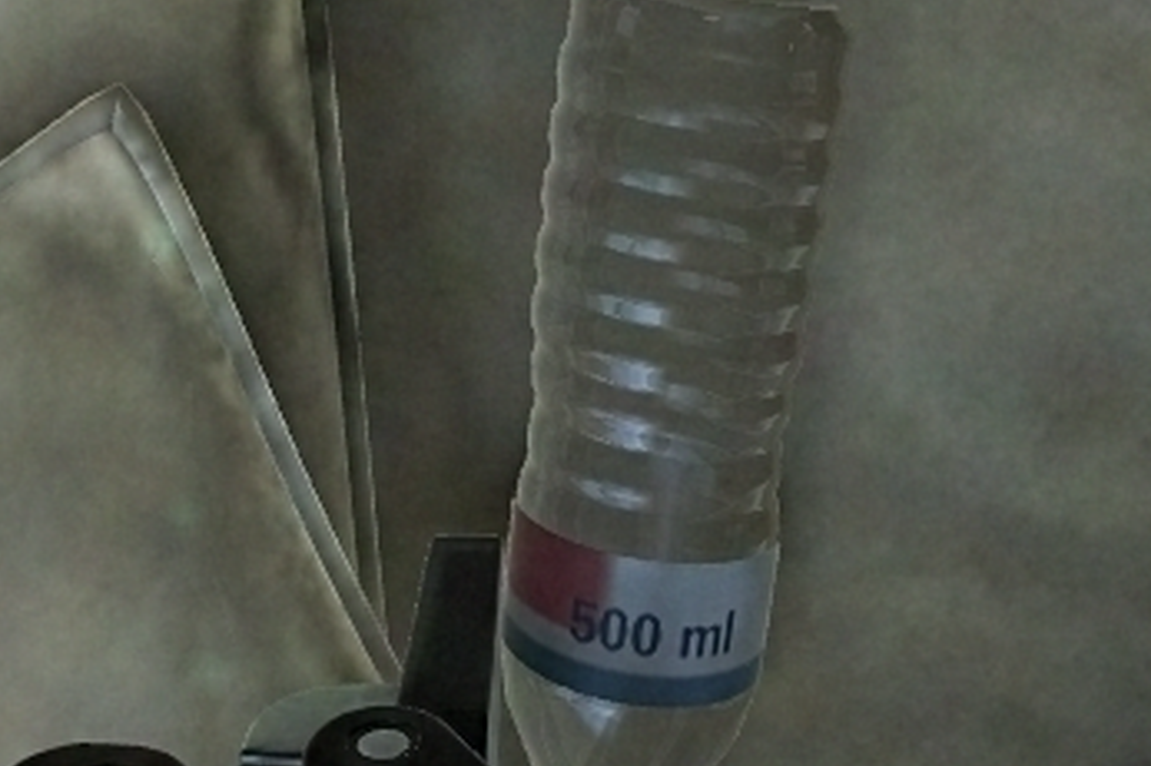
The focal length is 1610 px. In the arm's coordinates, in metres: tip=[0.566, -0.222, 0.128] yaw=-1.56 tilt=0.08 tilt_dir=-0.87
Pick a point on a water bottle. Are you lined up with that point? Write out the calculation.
Water bottle: at (688, 409)
Where the gripper would land: (646, 289)
Error right in the image ≈ 0.010 m
Error up in the image ≈ -0.025 m
Image right, in the arm's axes = (cos(yaw), sin(yaw)) = (cos(-1.56), sin(-1.56)) = (0.011, -1.000)
Image up, in the arm's axes = (-sin(yaw), cos(yaw)) = (1.000, 0.011)
Move = error right × image right + error up × image up = 0.010 × (0.011, -1.000) + (-0.025) × (1.000, 0.011) = (-0.025, -0.010) m
Target = tip + move = (0.566, -0.222) + (-0.025, -0.010) = (0.541, -0.232) m
Distance to move = √((-0.025)² + (-0.010)²) = 0.027 m
Lined up (within 0.02 m)? 0.027 ≥ 0.02, so no
